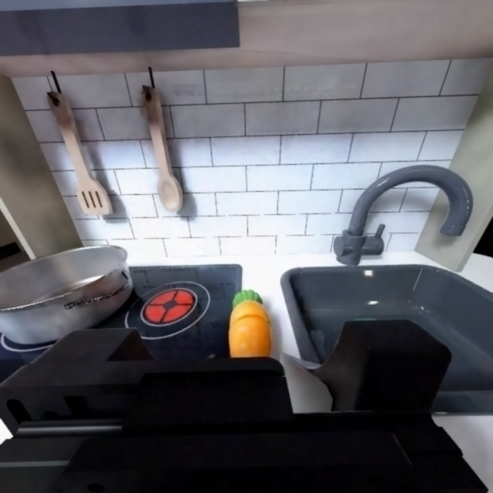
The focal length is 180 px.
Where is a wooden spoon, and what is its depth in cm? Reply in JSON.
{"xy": [166, 187], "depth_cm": 26.1}
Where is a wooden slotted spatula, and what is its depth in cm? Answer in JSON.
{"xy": [91, 200], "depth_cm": 26.7}
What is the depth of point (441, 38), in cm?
17.6
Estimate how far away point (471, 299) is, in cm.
22.4
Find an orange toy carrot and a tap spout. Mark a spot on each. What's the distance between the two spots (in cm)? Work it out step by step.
Orange toy carrot: at (253, 338), depth: about 13.4 cm
Tap spout: at (461, 188), depth: about 21.2 cm
Offset across the image: about 28.0 cm
Depth offset = 21.2 - 13.4 = 7.8 cm
Total distance = sqrt(offset across the image^2 + depth offset^2) = sqrt(28.0^2 + 7.8^2) = 29.1 cm
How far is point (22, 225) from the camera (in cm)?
23.5
